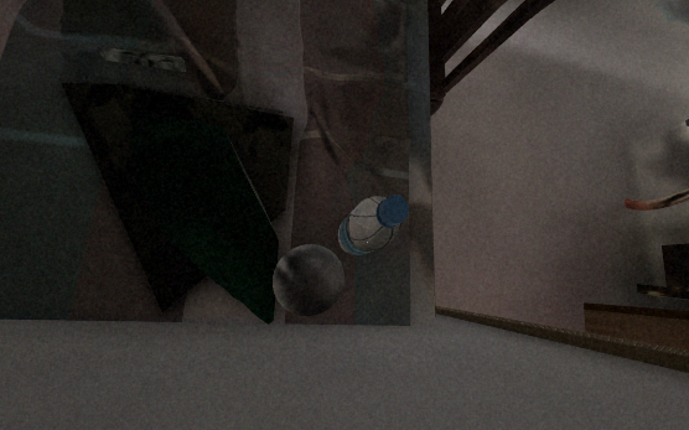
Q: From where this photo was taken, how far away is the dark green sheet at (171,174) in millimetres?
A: Roughly 453 mm
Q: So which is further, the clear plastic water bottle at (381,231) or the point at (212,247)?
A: The point at (212,247)
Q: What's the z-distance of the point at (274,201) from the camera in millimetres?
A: Roughly 501 mm
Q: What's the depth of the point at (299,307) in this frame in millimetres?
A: Roughly 393 mm
